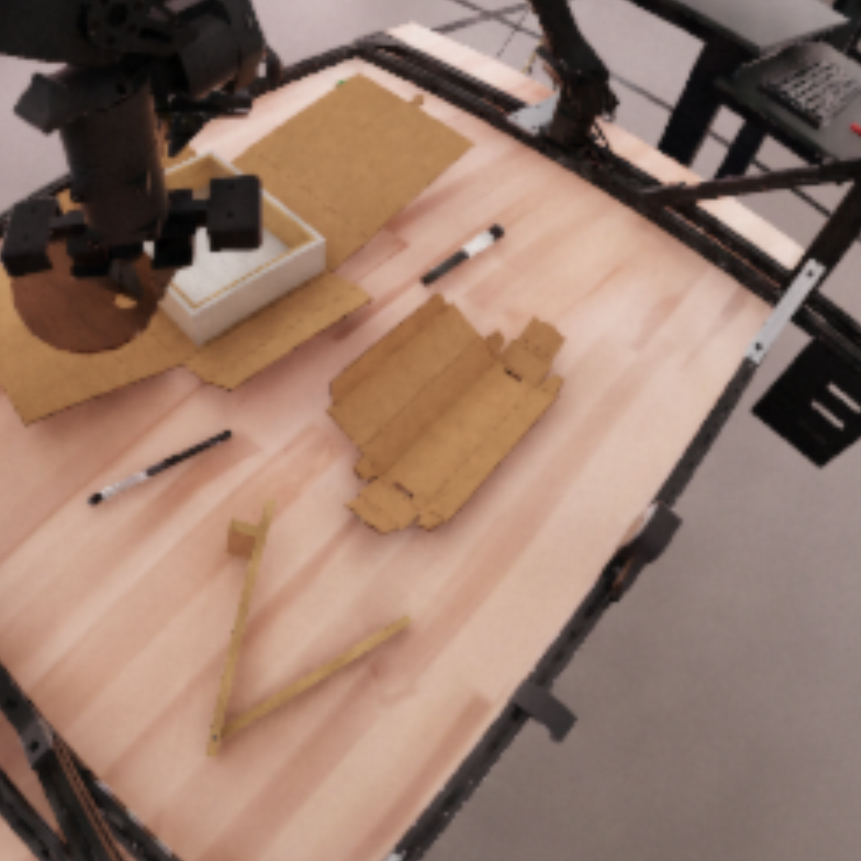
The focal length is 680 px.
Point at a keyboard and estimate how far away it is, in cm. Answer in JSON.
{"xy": [817, 78], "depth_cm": 111.4}
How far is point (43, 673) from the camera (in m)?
0.412
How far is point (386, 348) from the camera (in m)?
0.563
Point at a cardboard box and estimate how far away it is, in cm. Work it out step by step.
Pixel: (449, 393)
Opposite edges: (369, 346), (500, 461)
Span in pixels = sqrt((500 - 369)^2 + (461 - 346)^2) = 174 px
Actual span ≈ 14.7 cm
Depth = focal length * actual span / span in pixels = 680 * 14.7 / 174 = 57.4 cm
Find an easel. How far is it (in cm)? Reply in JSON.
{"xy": [253, 537], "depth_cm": 43.9}
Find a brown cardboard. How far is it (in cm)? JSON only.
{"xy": [355, 169], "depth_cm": 68.6}
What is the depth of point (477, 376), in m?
0.622
